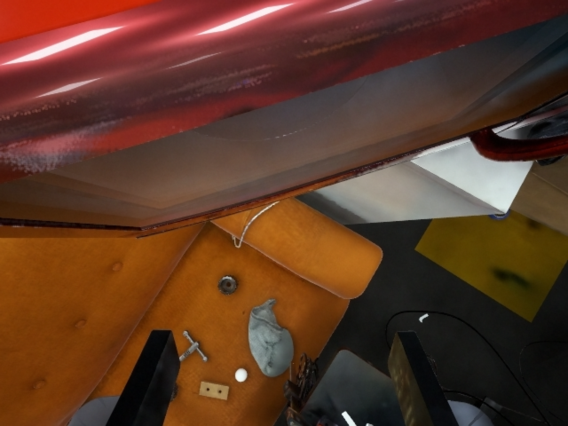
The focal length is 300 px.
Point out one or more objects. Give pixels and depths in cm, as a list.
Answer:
- dark scalloped ring (235, 284): 93.4 cm
- small tan block (214, 387): 93.4 cm

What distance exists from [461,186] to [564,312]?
5.100ft

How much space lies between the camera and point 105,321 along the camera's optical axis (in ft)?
2.651

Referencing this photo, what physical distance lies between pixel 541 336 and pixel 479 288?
343mm

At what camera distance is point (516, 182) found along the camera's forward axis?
0.341 meters

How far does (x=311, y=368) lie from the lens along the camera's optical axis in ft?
2.412

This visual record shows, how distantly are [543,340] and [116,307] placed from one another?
1732mm

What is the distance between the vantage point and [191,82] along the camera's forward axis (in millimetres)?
67

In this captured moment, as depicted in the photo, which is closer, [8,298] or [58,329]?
[8,298]

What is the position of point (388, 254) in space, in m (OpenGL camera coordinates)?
(0.477, -0.189, -1.394)

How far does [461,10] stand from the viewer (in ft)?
0.227

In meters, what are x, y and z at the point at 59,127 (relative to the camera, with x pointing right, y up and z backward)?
(-0.051, 0.019, -0.069)

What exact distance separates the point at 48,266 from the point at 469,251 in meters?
1.537

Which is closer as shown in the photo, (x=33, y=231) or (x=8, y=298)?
(x=33, y=231)

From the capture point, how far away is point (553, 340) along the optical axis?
1363 mm

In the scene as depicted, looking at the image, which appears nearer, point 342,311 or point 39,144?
point 39,144

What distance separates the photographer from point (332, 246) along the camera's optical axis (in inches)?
32.18

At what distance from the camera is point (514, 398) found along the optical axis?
135.3cm
